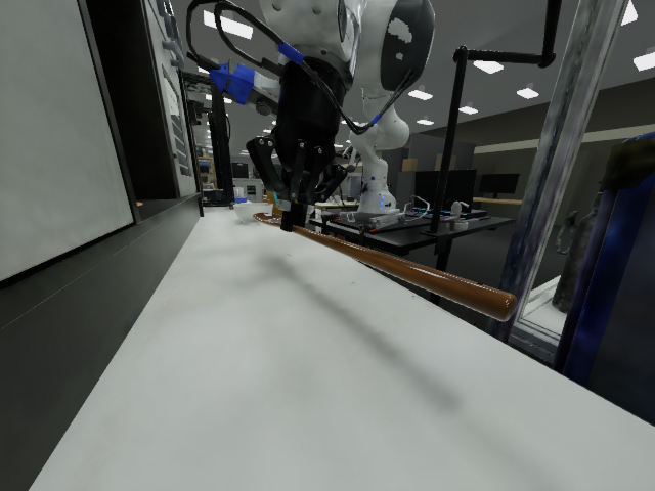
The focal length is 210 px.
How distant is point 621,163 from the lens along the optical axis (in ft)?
0.443

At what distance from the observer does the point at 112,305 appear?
0.482 feet

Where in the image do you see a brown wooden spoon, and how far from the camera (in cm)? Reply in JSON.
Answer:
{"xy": [503, 311], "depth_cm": 9.0}

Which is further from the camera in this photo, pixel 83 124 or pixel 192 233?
pixel 192 233

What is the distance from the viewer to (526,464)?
3.54 inches

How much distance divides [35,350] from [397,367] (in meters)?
0.184

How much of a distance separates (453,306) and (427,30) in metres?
1.950

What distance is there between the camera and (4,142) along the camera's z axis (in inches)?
2.99

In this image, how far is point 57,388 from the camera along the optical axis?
9.8 cm

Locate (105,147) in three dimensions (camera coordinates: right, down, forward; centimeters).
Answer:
(-15.4, -6.8, 14.3)

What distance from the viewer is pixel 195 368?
0.134 meters

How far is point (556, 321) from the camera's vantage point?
38.9 centimetres

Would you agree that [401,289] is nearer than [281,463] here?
No

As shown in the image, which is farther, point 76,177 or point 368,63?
point 368,63

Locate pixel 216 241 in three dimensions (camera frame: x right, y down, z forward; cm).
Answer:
(-22.5, -0.7, 41.6)

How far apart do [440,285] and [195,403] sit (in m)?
0.149

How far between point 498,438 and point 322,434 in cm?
8.5

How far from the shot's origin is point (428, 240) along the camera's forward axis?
2.552ft
